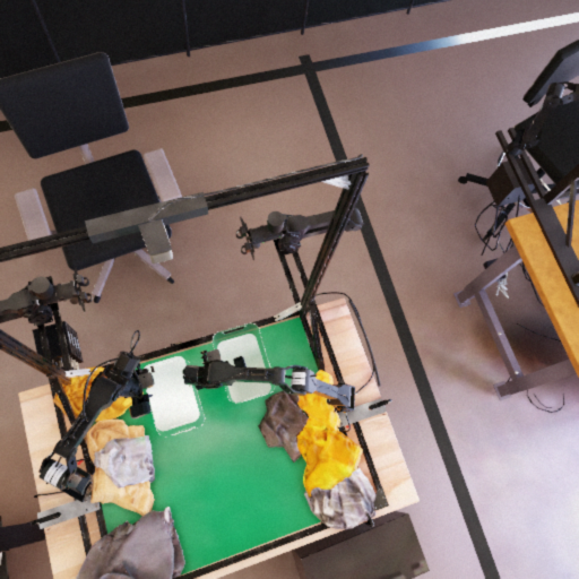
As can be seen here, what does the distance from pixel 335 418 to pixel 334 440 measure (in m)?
0.072

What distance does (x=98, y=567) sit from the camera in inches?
69.86

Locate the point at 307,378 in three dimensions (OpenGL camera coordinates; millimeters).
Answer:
(53, -266, -1704)

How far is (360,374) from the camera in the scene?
2100 millimetres

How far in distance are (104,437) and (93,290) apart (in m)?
1.155

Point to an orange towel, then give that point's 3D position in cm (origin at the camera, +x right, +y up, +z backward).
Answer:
[325, 465], at (12.0, -59.5, -192.3)

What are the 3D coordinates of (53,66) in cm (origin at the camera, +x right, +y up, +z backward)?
(-89.4, 84.7, -215.5)

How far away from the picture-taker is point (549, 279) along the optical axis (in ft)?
7.483

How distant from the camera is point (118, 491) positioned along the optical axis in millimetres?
1835

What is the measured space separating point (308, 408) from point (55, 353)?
0.917 meters

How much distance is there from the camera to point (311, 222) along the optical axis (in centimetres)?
202.1

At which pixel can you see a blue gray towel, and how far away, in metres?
[121,452], 1.869 metres

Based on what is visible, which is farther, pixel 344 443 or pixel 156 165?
pixel 156 165

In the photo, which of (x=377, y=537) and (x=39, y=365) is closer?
(x=39, y=365)

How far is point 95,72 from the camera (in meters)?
2.222

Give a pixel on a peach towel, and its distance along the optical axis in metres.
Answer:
(132, 501), 1.847 metres

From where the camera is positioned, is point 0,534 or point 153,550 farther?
point 0,534

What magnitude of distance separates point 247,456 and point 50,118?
158.0 cm

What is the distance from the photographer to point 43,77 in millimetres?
2146

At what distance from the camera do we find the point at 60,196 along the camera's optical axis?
2580 millimetres
